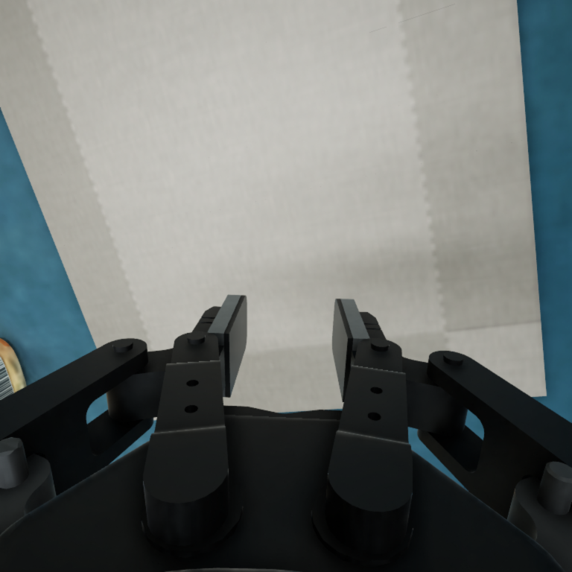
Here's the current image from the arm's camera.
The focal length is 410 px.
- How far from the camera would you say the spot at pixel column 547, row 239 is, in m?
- About 0.217 m.
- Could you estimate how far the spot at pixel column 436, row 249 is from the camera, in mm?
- About 230 mm.
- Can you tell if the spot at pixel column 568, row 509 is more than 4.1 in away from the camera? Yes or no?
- No.
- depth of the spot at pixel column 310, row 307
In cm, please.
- About 26.0 cm.
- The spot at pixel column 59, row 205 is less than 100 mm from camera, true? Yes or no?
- No.
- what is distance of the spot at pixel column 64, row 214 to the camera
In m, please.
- About 0.282 m.
